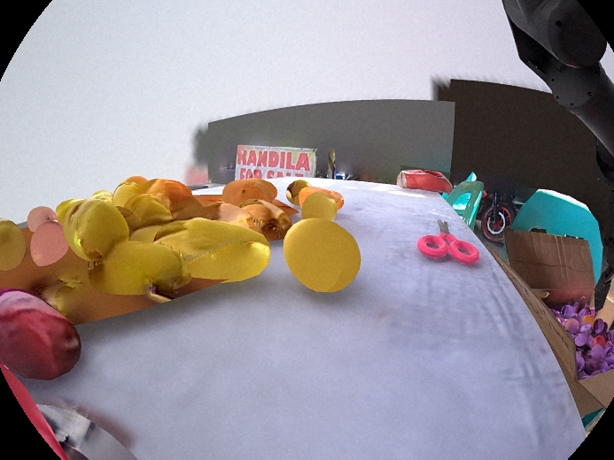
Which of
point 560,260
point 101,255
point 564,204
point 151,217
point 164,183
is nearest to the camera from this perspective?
point 101,255

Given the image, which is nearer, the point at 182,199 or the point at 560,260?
the point at 182,199

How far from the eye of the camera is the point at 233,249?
11.6 centimetres

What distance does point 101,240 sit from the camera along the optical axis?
87 millimetres

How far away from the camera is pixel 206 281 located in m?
0.118

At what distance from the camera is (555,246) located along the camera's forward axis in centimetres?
37.8

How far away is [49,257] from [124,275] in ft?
0.343

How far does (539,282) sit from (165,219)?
69.9 centimetres

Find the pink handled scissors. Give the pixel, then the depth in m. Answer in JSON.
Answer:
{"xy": [456, 252], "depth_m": 0.166}

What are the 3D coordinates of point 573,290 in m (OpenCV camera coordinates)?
(0.684, 0.164, 0.317)

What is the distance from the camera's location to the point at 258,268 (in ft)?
0.406

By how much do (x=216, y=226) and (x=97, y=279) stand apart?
0.076 metres

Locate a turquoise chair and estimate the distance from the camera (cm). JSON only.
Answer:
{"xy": [540, 215], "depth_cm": 41.9}

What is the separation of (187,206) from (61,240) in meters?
0.120

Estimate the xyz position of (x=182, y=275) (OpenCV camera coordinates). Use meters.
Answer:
(-0.064, 0.024, 0.111)

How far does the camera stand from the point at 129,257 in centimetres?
9.8

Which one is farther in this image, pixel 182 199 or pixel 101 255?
pixel 182 199

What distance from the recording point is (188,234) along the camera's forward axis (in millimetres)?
118

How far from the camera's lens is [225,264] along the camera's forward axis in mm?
116
